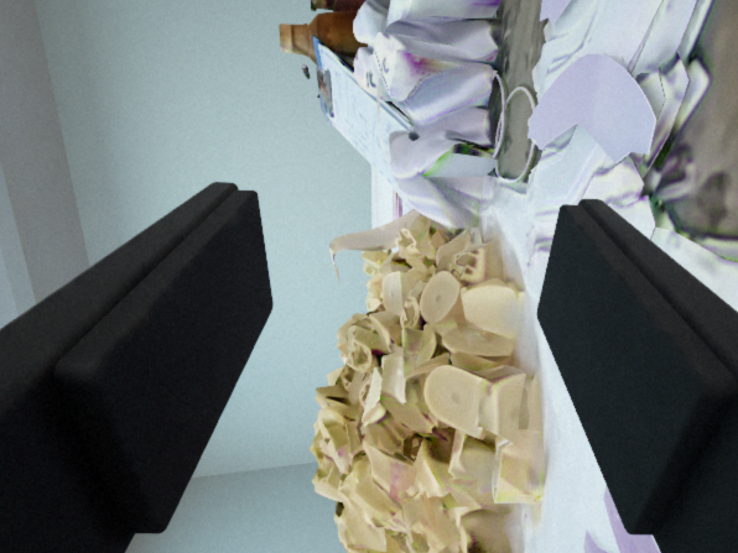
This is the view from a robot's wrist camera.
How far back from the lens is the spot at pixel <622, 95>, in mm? Approximately 169 millimetres.
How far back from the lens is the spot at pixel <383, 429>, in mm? Approximately 388 millimetres.
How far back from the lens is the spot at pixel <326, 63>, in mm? Approximately 542 millimetres.
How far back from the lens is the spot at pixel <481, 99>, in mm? Approximately 332 millimetres.
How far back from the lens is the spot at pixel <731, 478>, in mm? Approximately 33 millimetres.
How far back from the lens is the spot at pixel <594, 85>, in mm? Approximately 189 millimetres.
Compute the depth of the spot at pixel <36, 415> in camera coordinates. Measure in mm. Approximately 36 millimetres.
